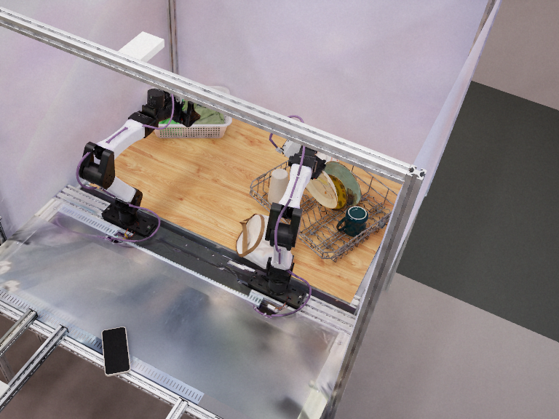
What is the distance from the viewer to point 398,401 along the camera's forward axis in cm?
270.7

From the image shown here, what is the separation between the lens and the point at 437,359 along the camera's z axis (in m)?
2.86

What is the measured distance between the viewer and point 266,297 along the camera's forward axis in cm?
210.4

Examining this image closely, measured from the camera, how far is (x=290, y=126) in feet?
3.85

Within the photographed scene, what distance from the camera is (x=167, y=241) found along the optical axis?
222.8 centimetres

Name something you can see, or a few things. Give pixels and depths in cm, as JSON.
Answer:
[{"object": "grey dish rack", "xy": [381, 223], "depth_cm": 225.5}, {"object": "phone", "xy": [116, 349], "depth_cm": 190.9}, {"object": "dark green mug", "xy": [359, 216], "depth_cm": 225.9}, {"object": "white basket", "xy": [226, 118], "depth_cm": 260.4}]

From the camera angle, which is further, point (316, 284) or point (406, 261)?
point (406, 261)

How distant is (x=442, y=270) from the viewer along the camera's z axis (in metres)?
3.22

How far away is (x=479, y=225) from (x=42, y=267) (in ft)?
7.75

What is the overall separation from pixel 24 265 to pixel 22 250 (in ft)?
0.23

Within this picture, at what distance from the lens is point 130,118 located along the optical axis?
2054mm

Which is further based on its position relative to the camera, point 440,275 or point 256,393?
point 440,275

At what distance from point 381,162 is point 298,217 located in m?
0.64

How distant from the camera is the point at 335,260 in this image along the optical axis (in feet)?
7.34

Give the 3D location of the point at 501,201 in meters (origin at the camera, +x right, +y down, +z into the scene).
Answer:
(1.300, -0.049, 3.602)

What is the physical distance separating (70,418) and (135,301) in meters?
0.83

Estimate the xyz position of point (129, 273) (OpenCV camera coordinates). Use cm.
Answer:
(-51.8, 21.9, 211.7)

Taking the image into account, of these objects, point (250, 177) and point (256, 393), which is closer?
point (256, 393)
